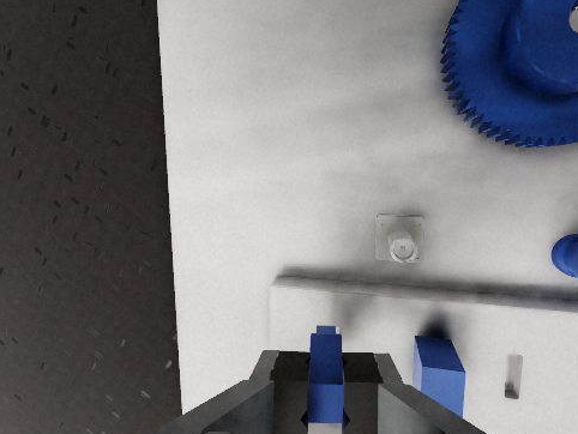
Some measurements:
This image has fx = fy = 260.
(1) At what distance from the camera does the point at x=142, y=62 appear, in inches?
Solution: 4.9
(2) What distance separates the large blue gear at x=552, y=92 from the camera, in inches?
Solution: 2.5
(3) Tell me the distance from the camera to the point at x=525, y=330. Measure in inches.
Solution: 3.1
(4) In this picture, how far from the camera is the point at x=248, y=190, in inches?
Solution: 4.5
